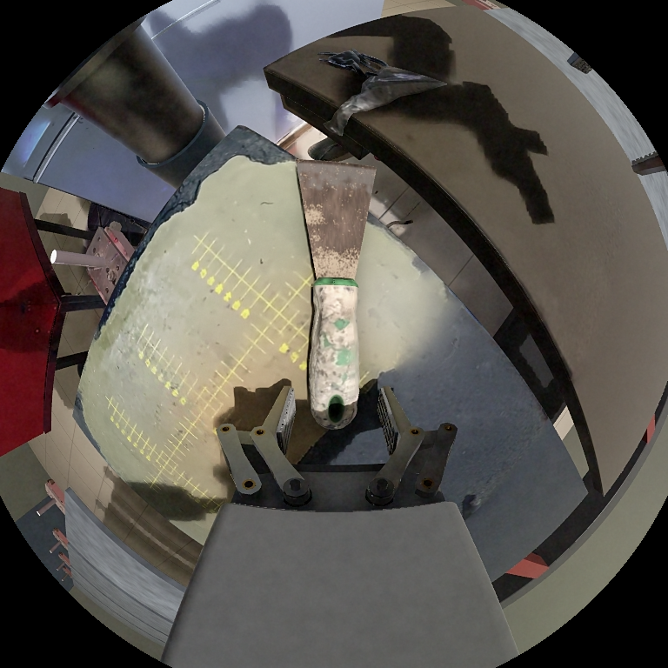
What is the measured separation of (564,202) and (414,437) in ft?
0.877

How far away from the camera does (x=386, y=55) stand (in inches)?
5.47

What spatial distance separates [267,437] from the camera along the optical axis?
12.1cm

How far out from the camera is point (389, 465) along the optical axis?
4.04 inches

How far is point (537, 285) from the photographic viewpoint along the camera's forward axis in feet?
0.544

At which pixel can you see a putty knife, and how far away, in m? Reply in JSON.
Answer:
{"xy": [340, 209], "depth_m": 0.186}

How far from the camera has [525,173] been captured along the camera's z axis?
0.506 ft

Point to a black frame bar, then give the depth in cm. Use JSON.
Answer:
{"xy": [76, 303], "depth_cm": 52.6}

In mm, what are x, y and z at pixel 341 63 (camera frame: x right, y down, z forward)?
(7, -241, 136)

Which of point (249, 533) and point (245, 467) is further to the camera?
point (245, 467)

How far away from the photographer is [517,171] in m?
0.154

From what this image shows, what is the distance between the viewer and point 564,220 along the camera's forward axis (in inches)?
6.24

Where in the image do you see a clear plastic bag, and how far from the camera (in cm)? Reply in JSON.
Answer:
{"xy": [402, 84], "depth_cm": 13.5}

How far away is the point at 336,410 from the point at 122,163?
84.0 centimetres

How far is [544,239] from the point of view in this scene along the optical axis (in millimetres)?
161

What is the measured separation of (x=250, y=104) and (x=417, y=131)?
89.4 cm

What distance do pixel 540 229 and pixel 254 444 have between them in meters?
0.271

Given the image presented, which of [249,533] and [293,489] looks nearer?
[249,533]

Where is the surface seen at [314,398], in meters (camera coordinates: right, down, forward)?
(-0.014, 0.048, 0.184)

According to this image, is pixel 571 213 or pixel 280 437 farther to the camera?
pixel 571 213
